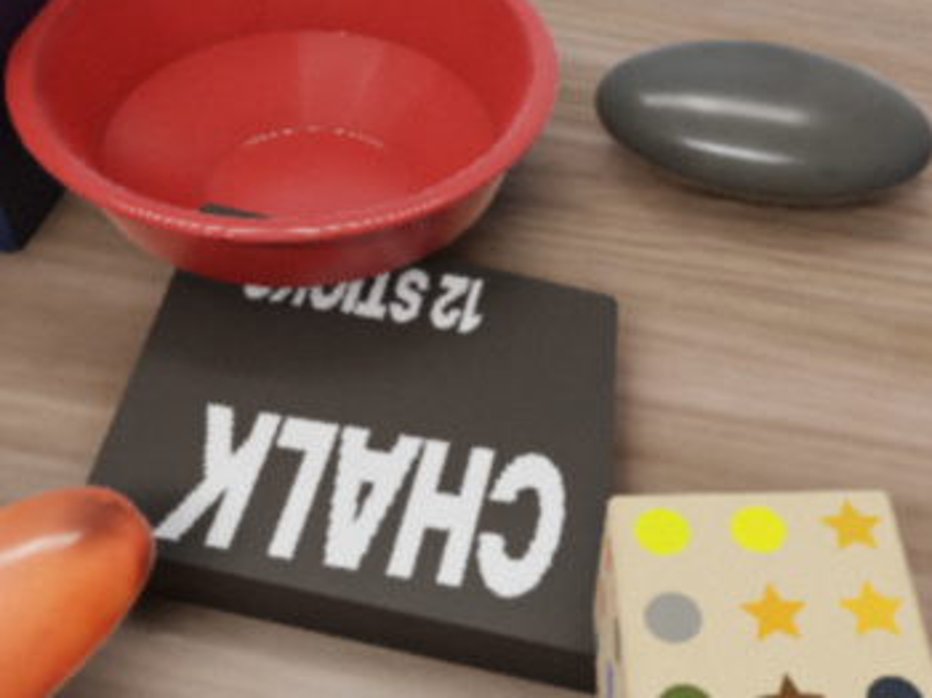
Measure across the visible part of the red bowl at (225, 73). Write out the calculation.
Physical span ≈ 15.0 cm
Edge pixels: (8, 101), (553, 101)
Span in the image = 553 - 8 = 545 px
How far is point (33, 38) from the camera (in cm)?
37.1
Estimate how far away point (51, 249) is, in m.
0.398
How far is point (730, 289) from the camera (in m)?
0.415
